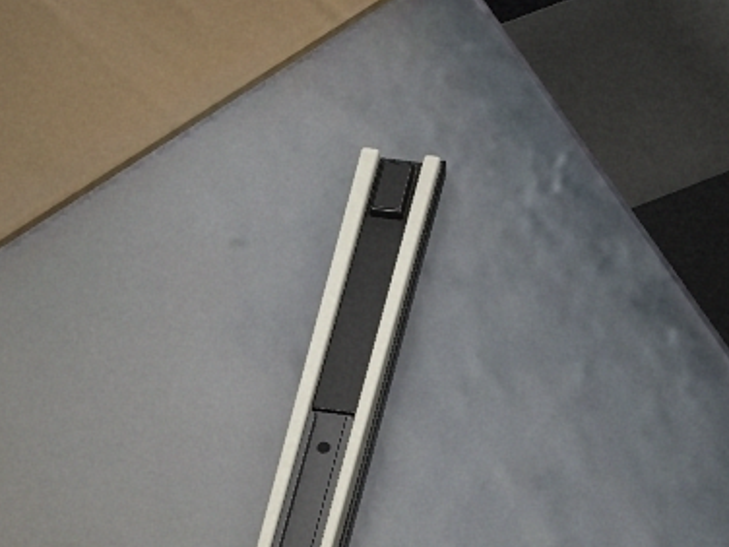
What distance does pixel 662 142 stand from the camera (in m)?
1.713

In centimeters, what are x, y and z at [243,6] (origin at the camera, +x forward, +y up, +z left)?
(106.4, 6.5, 2.9)

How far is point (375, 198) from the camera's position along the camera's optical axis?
1.013m

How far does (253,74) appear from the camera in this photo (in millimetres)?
1049

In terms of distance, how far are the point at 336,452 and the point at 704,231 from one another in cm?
72.1

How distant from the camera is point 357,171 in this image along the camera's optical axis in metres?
1.020

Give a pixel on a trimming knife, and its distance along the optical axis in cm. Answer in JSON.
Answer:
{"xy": [342, 385], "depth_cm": 98.0}

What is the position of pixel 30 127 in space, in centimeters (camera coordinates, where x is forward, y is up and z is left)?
(104.1, 3.5, 7.9)

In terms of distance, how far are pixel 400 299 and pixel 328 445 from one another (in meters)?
0.043

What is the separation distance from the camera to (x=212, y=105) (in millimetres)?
1043

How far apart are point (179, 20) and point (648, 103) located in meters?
0.684

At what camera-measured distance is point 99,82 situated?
1049 millimetres

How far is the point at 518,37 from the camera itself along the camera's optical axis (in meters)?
1.756

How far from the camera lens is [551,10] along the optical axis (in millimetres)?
1771
